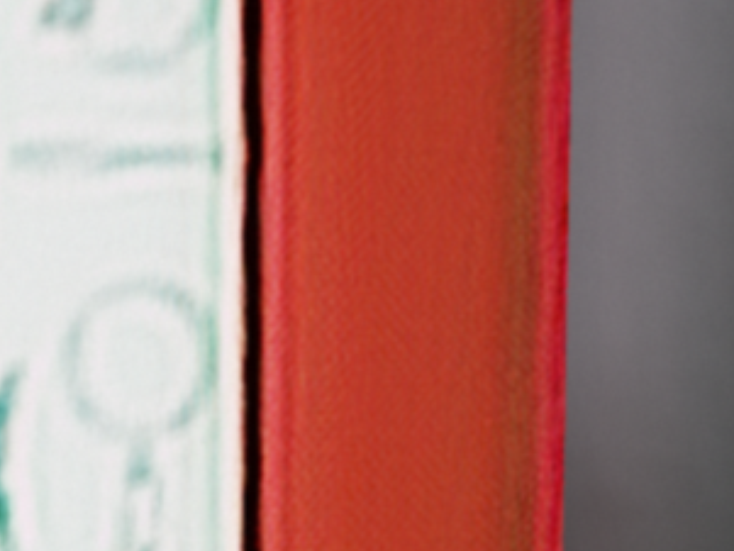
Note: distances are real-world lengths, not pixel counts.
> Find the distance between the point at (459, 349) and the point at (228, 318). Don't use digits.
Two centimetres.
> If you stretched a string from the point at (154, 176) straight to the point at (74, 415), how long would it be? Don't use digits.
Two centimetres.
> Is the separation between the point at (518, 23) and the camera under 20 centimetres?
Yes.
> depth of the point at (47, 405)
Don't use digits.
Eleven centimetres.
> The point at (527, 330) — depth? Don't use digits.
Twelve centimetres.
